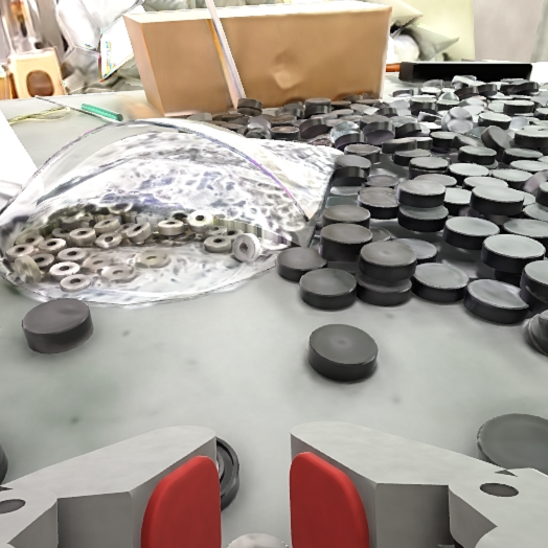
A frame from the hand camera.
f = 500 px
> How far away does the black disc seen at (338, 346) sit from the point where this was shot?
0.245 m.
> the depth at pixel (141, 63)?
0.742 m.
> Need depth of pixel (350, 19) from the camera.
0.702 m.
